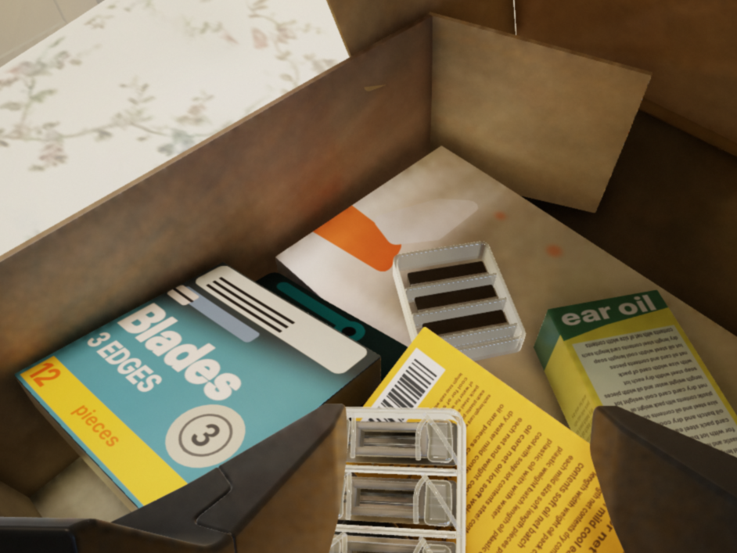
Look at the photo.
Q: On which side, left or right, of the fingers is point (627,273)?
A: right
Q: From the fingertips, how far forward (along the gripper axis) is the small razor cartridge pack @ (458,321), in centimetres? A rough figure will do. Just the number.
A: 11
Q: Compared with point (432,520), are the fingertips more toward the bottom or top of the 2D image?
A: top
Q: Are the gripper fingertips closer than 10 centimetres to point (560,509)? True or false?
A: true
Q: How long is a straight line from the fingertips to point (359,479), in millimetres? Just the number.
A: 51
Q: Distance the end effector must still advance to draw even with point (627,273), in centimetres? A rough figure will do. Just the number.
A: 15
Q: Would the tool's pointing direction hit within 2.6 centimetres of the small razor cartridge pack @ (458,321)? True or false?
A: true
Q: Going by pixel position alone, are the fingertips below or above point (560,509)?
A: above
